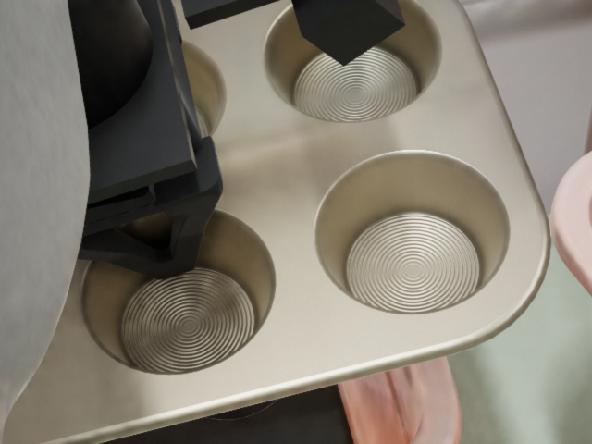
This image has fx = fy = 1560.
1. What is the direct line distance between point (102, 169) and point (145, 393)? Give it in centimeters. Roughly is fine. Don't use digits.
Eight centimetres
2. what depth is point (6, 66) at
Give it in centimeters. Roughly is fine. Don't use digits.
Thirty-two centimetres
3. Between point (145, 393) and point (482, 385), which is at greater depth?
Point (482, 385)
